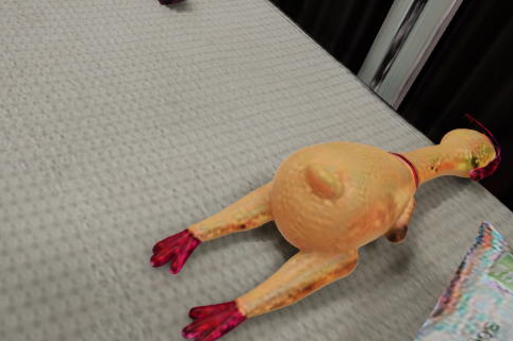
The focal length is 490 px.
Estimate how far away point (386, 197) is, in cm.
29.3
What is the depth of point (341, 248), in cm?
28.4
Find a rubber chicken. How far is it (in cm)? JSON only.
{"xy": [325, 224], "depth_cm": 27.6}
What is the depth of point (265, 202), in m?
0.310
